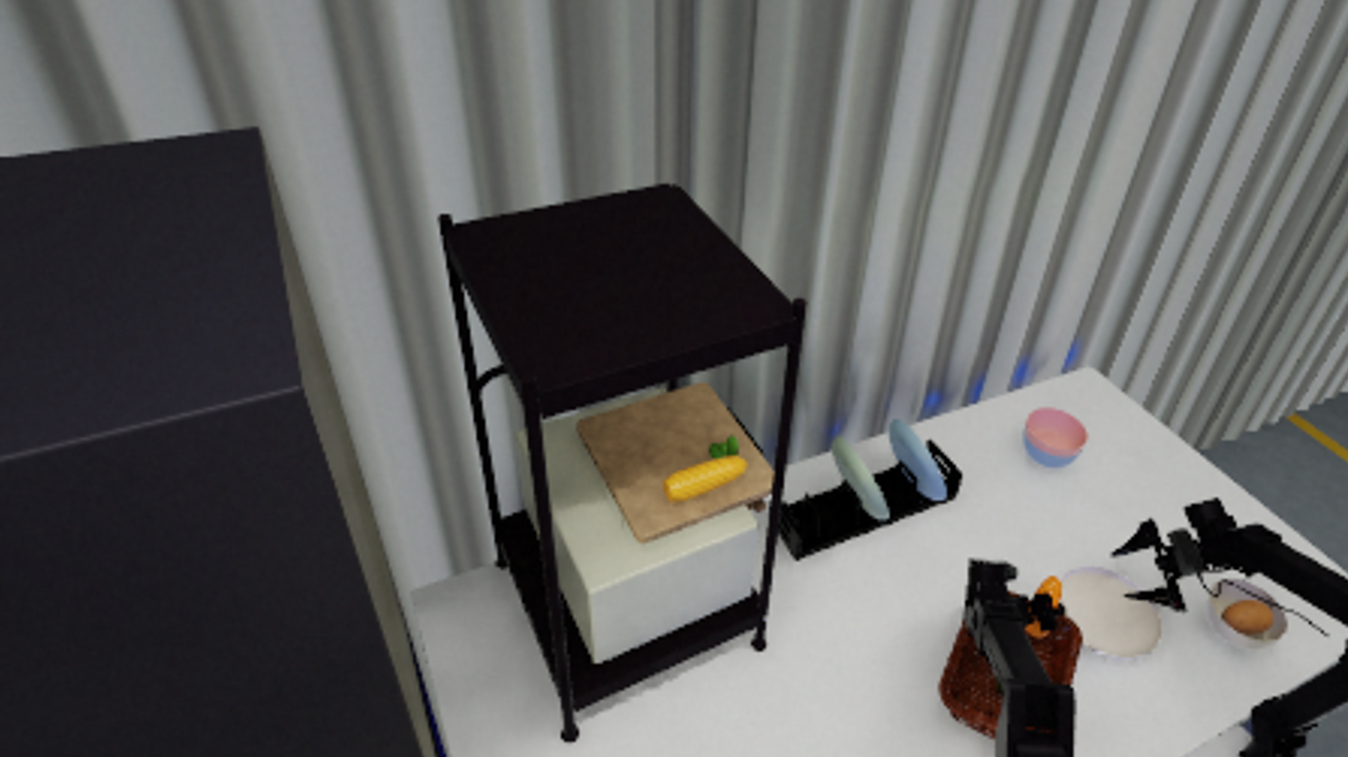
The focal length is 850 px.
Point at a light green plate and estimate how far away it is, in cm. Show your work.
Pixel: (857, 471)
Edges: (833, 440), (885, 518)
Span in the image = √((885 − 833)² + (518 − 440)²) = 94 px
Real span ≈ 18.6 cm
Depth = focal length × real span / span in the image = 850 × 18.6 / 94 = 168.2 cm
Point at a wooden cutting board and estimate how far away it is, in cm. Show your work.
Pixel: (628, 435)
Edges: (606, 484), (747, 429)
Span in the image = √((747 − 606)² + (484 − 429)²) = 151 px
Real span ≈ 26.7 cm
Depth = focal length × real span / span in the image = 850 × 26.7 / 151 = 150.3 cm
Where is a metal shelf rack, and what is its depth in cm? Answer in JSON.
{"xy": [667, 269], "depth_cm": 118.5}
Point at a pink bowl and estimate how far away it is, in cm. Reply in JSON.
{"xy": [1044, 423], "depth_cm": 206.3}
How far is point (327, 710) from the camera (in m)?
0.90
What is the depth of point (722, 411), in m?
1.56
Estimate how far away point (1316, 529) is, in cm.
293.7
